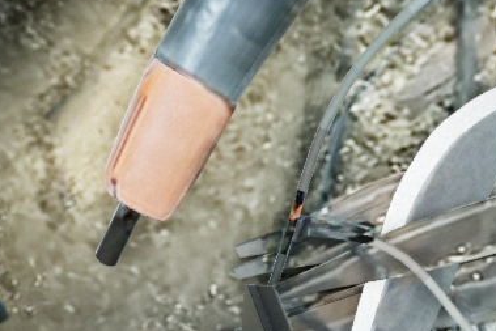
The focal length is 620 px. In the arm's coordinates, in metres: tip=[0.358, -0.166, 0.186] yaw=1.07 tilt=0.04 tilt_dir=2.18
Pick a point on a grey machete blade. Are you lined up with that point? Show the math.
Grey machete blade: pixel (471, 172)
Where the gripper would land: (108, 130)
Error right in the image ≈ 0.232 m
Error up in the image ≈ -0.021 m
Image right, in the arm's axes = (cos(yaw), sin(yaw)) = (cos(1.07), sin(1.07)) = (0.480, 0.877)
Image up, in the arm's axes = (-sin(yaw), cos(yaw)) = (-0.877, 0.480)
Move = error right * image right + error up * image up = 0.232 * (0.480, 0.877) + (-0.021) * (-0.877, 0.480) = (0.130, 0.193) m
New position = tip + move = (0.358, -0.166) + (0.130, 0.193) = (0.488, 0.027) m
Length of the move = sqrt(0.130^2 + 0.193^2) = 0.233 m
Lined up (within 0.02 m)? 0.233 >= 0.02, so no
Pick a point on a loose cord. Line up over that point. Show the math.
Loose cord: pixel (402, 257)
Where the gripper would land: (108, 130)
Error right in the image ≈ 0.178 m
Error up in the image ≈ -0.068 m
Image right, in the arm's axes = (cos(yaw), sin(yaw)) = (cos(1.07), sin(1.07)) = (0.480, 0.877)
Image up, in the arm's axes = (-sin(yaw), cos(yaw)) = (-0.877, 0.480)
Move = error right * image right + error up * image up = 0.178 * (0.480, 0.877) + (-0.068) * (-0.877, 0.480) = (0.145, 0.123) m
New position = tip + move = (0.358, -0.166) + (0.145, 0.123) = (0.503, -0.043) m
Length of the move = sqrt(0.145^2 + 0.123^2) = 0.190 m
Lined up already (within 0.02 m)? 0.190 >= 0.02, so no
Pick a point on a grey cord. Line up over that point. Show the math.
Grey cord: pixel (334, 105)
Where the gripper would land: (108, 130)
Error right in the image ≈ 0.129 m
Error up in the image ≈ 0.024 m
Image right, in the arm's axes = (cos(yaw), sin(yaw)) = (cos(1.07), sin(1.07)) = (0.480, 0.877)
Image up, in the arm's axes = (-sin(yaw), cos(yaw)) = (-0.877, 0.480)
Move = error right * image right + error up * image up = 0.129 * (0.480, 0.877) + 0.024 * (-0.877, 0.480) = (0.041, 0.125) m
New position = tip + move = (0.358, -0.166) + (0.041, 0.125) = (0.399, -0.041) m
Length of the move = sqrt(0.041^2 + 0.125^2) = 0.132 m
Lined up already (within 0.02 m)? 0.132 >= 0.02, so no
